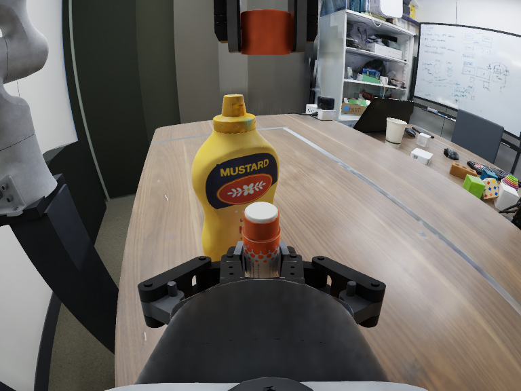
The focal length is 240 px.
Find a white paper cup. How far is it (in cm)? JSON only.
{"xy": [393, 139], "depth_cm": 81.6}
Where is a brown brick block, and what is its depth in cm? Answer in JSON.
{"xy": [460, 168], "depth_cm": 61.1}
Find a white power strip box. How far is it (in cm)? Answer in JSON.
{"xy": [328, 113], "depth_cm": 91.6}
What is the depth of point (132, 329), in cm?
19.4
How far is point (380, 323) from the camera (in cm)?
20.2
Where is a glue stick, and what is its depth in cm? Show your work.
Pixel: (264, 234)
Endpoints: (242, 239), (280, 239)
Apparent size = 280 - 242 = 38 px
Actual size: about 2.6 cm
Distance = focal length * actual size / apparent size = 240 * 2.6 / 38 = 16.4 cm
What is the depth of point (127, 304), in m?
0.220
